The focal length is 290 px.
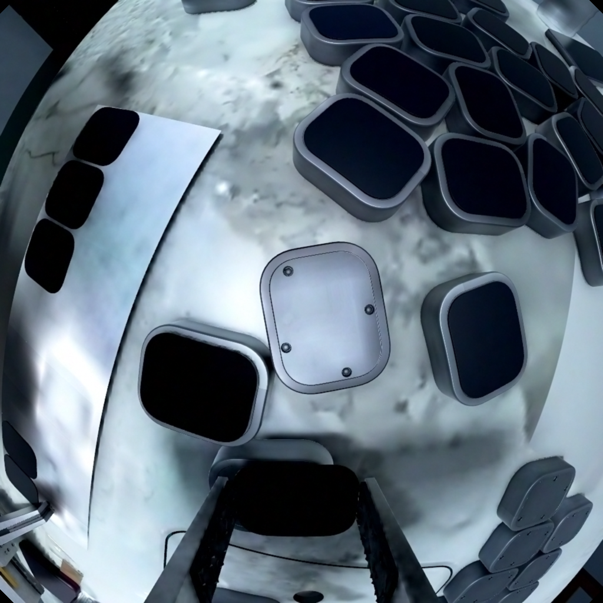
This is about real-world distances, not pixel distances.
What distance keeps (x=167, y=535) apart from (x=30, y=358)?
15.6 centimetres

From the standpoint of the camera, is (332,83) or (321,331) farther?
(332,83)

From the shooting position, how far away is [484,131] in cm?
11.5

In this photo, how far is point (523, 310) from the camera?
0.136 m

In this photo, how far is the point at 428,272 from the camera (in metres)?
0.136

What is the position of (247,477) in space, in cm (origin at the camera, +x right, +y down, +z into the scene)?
(-2.2, 7.0, 9.9)

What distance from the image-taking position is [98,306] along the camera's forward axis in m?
0.134

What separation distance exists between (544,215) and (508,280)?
0.052m

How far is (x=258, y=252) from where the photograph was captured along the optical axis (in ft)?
0.448

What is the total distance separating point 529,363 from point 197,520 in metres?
0.189

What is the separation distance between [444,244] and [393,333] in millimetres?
55

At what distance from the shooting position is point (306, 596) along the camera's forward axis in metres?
0.143

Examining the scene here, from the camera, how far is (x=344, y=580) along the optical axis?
0.136m

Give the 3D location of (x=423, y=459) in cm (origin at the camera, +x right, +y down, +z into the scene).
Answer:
(6.9, 8.9, 13.6)

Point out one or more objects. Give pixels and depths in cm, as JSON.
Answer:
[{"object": "grey square case", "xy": [335, 320], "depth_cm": 11.6}, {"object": "rounded square block", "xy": [476, 340], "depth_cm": 11.4}, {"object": "white sheet", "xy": [53, 344], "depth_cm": 13.5}, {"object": "black-topped case", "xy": [476, 181], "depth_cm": 11.4}]

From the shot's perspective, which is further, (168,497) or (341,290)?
(168,497)

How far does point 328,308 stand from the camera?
0.380ft
